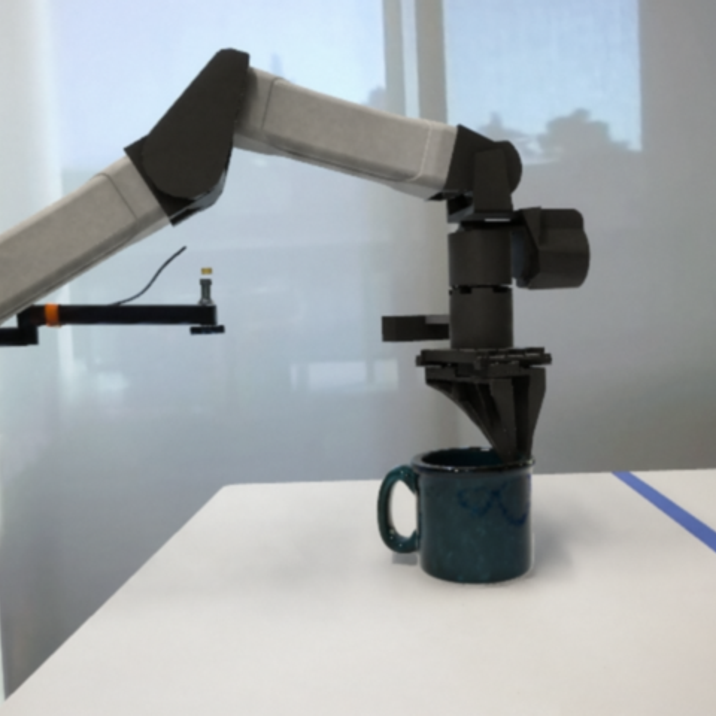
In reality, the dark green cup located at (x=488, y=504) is 5.2 in wide.
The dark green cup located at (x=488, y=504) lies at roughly 23.6 in from the camera.
